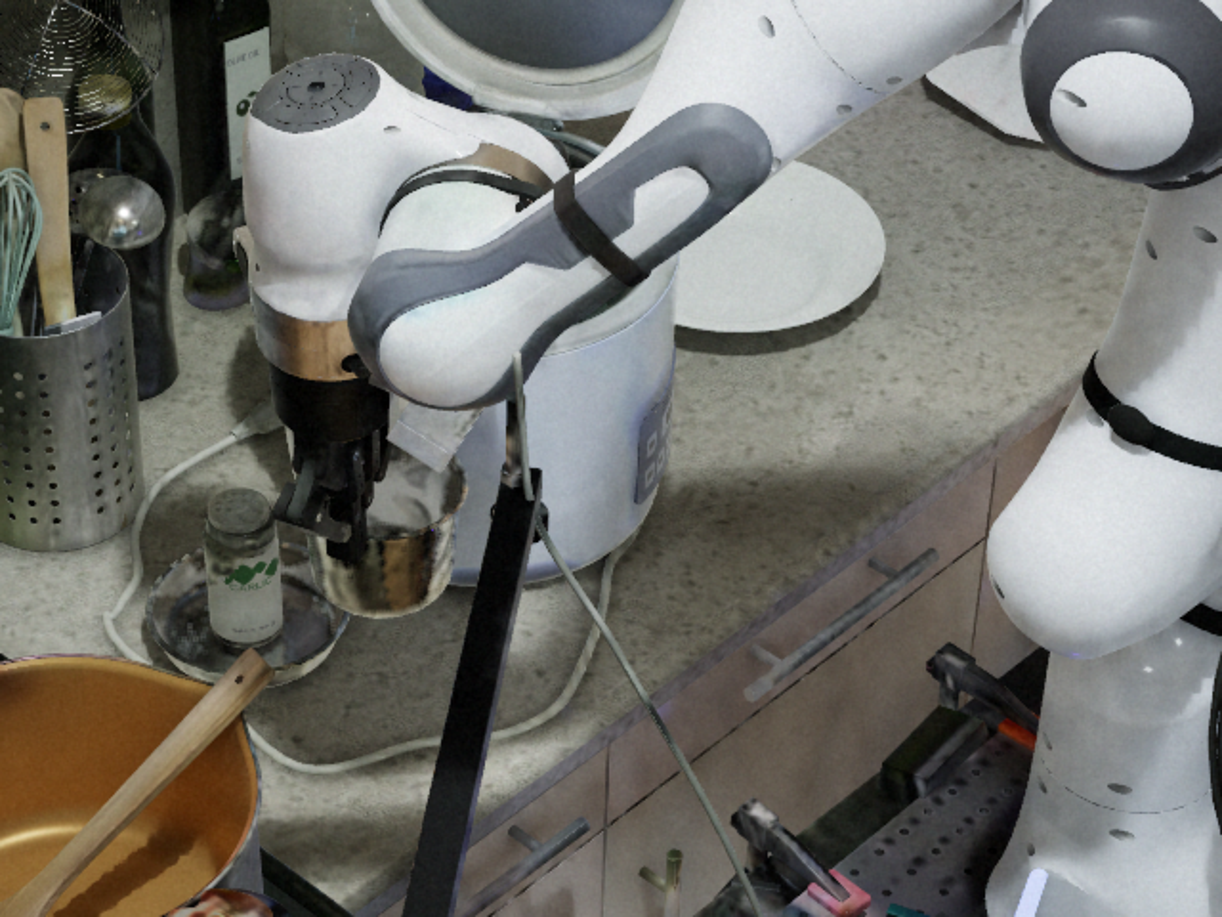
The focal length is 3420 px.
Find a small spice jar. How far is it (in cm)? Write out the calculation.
Position in the image: (231, 595)
Edges: (206, 578), (280, 573)
Size in the image = sqrt((280 - 206)^2 + (578 - 573)^2) = 74 px
Physical size: about 4.8 cm
Depth = focal length * physical size / size in the image = 3420 * 4.8 / 74 = 221.8 cm
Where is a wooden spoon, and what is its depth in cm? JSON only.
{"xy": [42, 161], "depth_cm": 224.6}
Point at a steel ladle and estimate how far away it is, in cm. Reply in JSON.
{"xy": [128, 207], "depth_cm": 226.5}
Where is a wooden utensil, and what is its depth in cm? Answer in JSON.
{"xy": [35, 895], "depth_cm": 191.4}
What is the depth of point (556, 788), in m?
2.274
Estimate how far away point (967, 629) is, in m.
2.648
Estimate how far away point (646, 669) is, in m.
2.242
